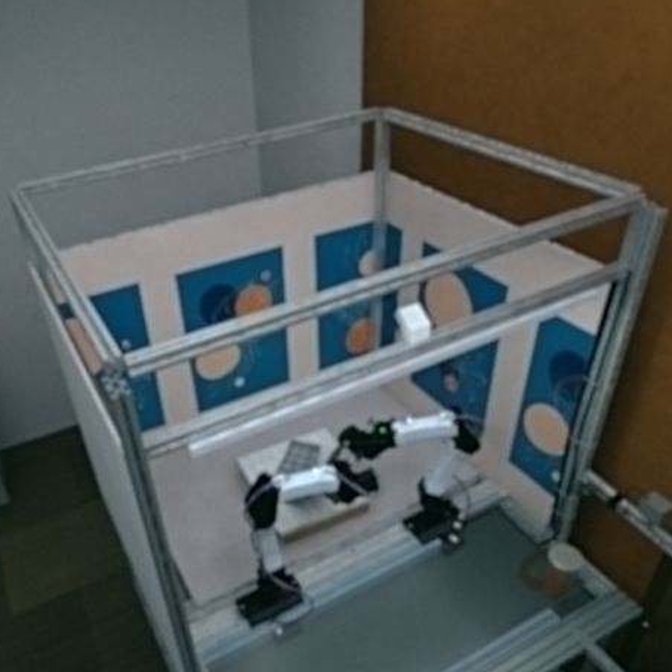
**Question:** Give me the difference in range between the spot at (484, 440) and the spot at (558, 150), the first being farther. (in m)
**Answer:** ~0.46 m

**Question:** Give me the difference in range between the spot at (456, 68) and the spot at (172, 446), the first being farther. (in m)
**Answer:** ~0.98 m

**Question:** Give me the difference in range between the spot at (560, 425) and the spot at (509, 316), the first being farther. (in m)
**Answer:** ~0.52 m

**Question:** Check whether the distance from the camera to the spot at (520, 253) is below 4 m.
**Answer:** yes

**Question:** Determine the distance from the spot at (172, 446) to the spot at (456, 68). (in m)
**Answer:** ~1.56 m

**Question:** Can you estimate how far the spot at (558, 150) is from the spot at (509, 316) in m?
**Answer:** ~0.64 m

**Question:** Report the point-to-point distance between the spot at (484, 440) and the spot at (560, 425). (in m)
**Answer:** ~0.38 m

